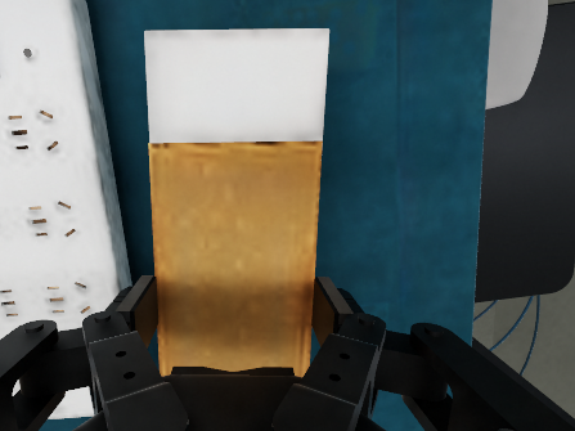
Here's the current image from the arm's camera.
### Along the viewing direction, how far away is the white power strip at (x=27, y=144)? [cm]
14.2 cm

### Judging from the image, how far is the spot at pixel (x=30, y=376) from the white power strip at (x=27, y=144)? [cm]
10.7 cm

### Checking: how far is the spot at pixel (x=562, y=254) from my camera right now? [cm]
90.0 cm

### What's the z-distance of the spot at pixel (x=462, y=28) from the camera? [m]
0.195 m

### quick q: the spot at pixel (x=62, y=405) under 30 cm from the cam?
Yes

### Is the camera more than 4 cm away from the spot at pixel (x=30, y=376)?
Yes

